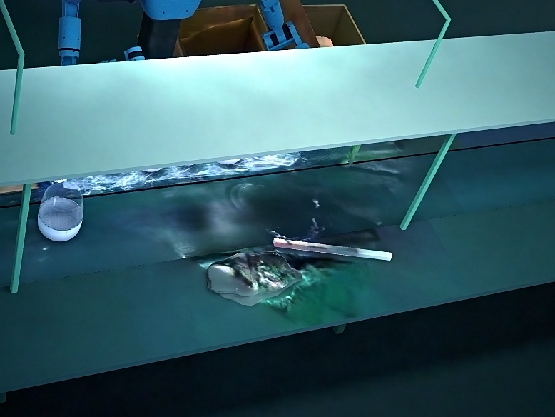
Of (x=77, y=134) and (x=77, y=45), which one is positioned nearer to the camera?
(x=77, y=134)

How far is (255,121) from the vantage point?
12.652ft

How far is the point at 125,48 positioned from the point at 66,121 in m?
2.46

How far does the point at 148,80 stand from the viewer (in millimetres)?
3856

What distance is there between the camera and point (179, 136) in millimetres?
3714

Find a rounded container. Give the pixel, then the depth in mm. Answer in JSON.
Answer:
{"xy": [68, 215], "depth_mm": 4007}

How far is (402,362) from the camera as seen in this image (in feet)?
16.68

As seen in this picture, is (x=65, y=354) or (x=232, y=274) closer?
(x=65, y=354)

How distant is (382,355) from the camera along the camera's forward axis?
5.08 metres

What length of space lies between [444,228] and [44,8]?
2.69 m

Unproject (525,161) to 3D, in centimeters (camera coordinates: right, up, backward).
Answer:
(116.0, 21.9, -510.2)

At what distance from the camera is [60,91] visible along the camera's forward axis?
12.181 ft

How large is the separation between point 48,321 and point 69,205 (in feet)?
1.68

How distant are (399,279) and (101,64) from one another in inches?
57.93

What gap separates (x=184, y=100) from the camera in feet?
12.59

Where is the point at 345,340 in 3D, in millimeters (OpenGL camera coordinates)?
(316, -611, -5086)

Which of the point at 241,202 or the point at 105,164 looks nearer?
the point at 105,164

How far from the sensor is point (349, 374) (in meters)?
4.96
